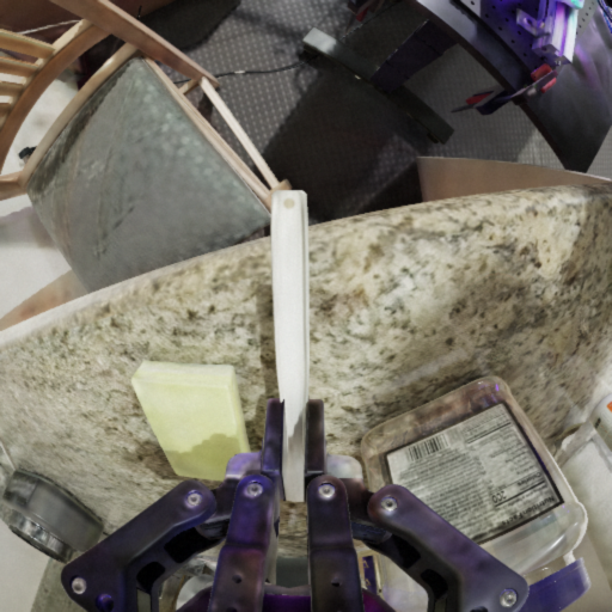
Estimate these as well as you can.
The depth at the wooden chair seen at [98, 173] is 40.4cm.
From the viewpoint of this photo, the yellow sponge seen at [184, 415] is 18.1cm away.
Taking depth into account, pixel [255, 84] and the yellow sponge seen at [184, 415] are 109.0cm apart.
The distance from the wooden chair seen at [98, 173] to pixel [91, 355] is 39.5cm.
The depth of pixel [29, 273] is 55.4cm.
In terms of distance to the camera, between pixel [91, 355] and pixel [255, 84] the larger belongs to pixel [255, 84].
The photo places pixel [416, 208] at a depth of 15.6cm.
